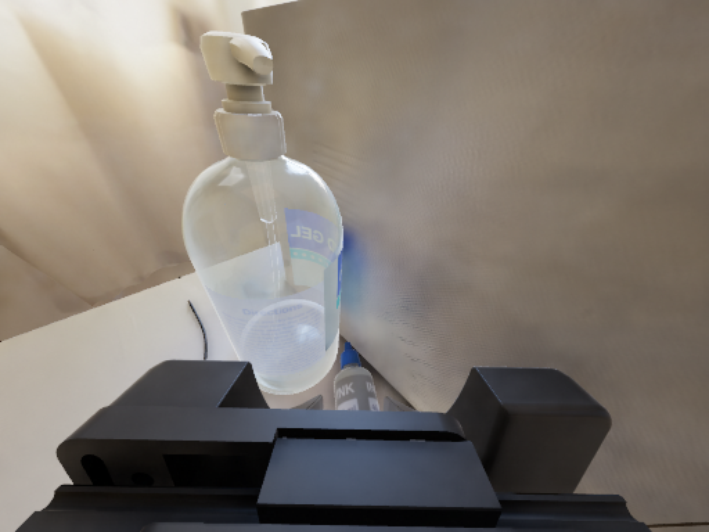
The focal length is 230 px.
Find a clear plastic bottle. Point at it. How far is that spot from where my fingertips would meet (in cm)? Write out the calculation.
Where the fingertips would meet: at (353, 401), depth ≈ 14.4 cm
Clear plastic bottle: at (265, 230), depth ≈ 10.9 cm
Ahead = object depth - fingertip depth = 10.9 - 14.4 = -3.5 cm
Right of the fingertips ≈ -4.2 cm
Down from the fingertips ≈ -10.2 cm
Total distance = sqrt(ahead^2 + right^2 + down^2) = sqrt((-3.5)^2 + (-4.2)^2 + (-10.2)^2) = 11.6 cm
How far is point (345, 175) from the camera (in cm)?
15.1
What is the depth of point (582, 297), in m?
0.086
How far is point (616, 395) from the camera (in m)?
0.091
